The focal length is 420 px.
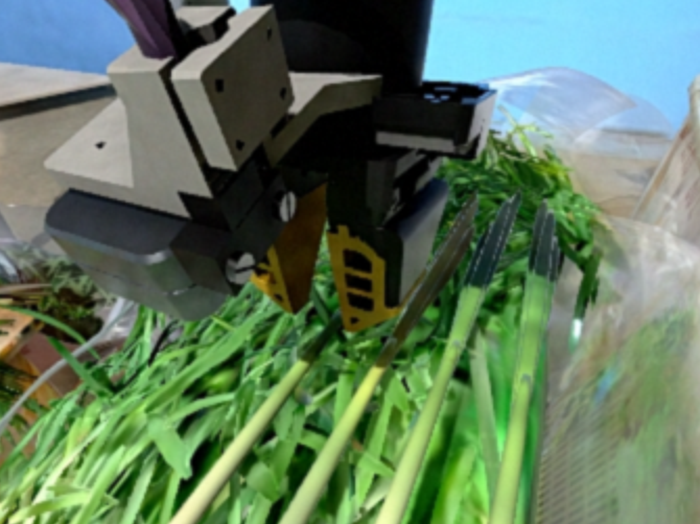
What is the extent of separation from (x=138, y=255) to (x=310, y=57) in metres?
0.08

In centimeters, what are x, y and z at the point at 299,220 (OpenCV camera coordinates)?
(-2.3, -1.6, 17.6)

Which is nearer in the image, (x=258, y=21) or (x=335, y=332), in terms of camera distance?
(x=258, y=21)

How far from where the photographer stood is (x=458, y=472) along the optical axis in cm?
17.5

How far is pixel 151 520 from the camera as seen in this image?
0.488 feet

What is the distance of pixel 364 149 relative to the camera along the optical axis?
14.3 cm

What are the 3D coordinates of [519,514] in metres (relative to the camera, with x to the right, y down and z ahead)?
(0.073, 0.113, 0.188)

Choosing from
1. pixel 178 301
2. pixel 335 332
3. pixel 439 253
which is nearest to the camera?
pixel 178 301

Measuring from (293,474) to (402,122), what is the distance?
13.9 cm

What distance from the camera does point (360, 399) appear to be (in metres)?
0.16

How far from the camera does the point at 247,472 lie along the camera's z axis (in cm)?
14.0

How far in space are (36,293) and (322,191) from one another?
33.4 cm

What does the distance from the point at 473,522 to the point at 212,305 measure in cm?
15.1

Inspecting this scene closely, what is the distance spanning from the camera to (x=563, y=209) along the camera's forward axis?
1.371 feet

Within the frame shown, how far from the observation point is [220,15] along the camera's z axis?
65 millimetres

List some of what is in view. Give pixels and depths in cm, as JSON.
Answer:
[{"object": "green vegetable stalk", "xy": [241, 451], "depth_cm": 13.6}]

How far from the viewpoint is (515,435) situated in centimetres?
15.1

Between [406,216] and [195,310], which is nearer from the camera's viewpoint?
[195,310]
